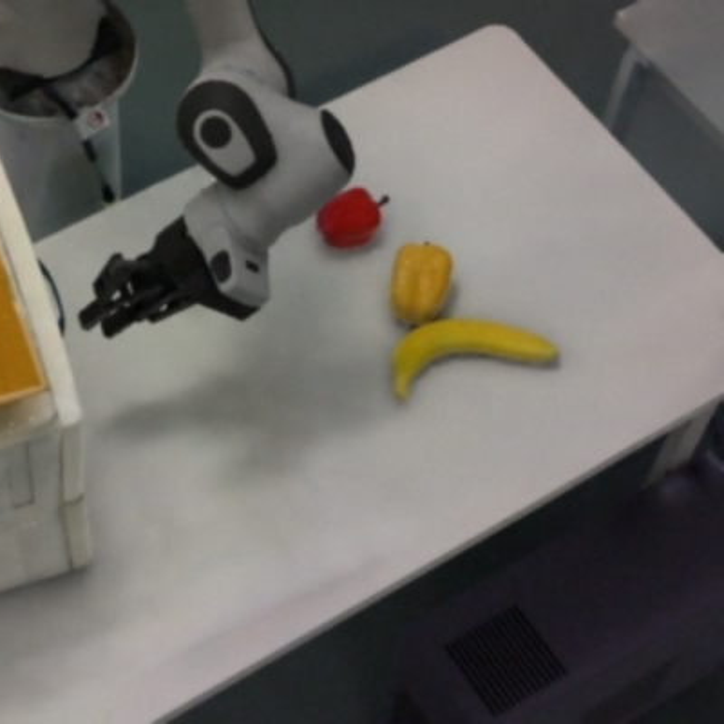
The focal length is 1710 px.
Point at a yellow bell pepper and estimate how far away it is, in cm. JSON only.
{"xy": [420, 299], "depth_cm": 200.2}
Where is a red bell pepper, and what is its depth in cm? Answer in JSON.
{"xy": [355, 221], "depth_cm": 205.8}
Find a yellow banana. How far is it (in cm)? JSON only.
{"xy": [409, 359], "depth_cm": 198.2}
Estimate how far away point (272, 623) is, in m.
1.843
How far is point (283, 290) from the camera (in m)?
2.072
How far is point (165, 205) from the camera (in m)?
2.143
